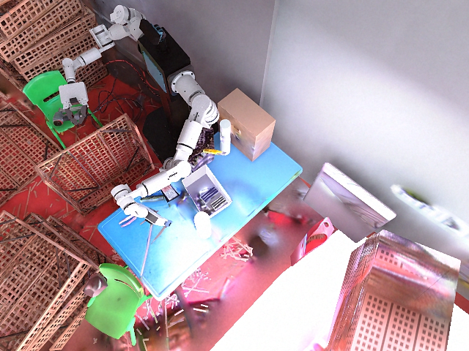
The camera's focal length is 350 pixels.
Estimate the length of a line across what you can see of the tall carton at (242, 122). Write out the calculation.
Actual span ≈ 45.2 cm
Edge pixels: (219, 101), (269, 146)
Span in pixels = √((269 - 219)² + (146 - 101)²) = 67 px
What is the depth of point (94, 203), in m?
2.683
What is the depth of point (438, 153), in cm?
168.4
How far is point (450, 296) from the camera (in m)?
1.884
